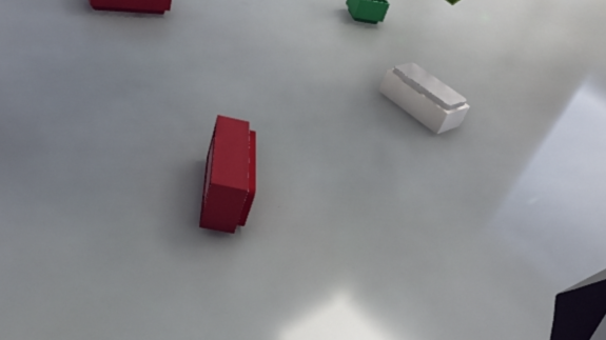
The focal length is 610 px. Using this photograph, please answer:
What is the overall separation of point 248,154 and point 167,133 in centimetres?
7.5

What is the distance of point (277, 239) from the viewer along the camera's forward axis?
33.4 cm

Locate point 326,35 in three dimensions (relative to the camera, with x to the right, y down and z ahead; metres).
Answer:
(0.021, -0.123, 0.564)

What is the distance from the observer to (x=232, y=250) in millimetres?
318

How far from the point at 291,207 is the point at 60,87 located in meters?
0.168

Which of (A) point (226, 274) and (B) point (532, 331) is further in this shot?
(B) point (532, 331)

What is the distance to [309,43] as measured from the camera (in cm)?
54.0

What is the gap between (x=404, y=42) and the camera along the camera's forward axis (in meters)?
0.602

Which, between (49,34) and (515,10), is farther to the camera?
(515,10)

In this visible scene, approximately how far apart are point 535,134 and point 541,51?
8.14 inches

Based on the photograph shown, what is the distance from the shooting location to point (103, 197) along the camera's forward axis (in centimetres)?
32.1

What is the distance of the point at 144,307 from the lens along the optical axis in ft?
0.897

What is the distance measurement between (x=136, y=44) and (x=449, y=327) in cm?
30.0

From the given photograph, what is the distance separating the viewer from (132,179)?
338mm

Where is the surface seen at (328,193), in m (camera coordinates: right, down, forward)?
(0.016, 0.014, 0.379)

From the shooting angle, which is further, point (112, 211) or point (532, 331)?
point (532, 331)

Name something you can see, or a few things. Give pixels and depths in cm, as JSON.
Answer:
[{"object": "white toy brick", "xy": [451, 108], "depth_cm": 46.9}, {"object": "small green toy brick", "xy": [359, 3], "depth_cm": 59.4}]

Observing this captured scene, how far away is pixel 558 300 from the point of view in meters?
0.107
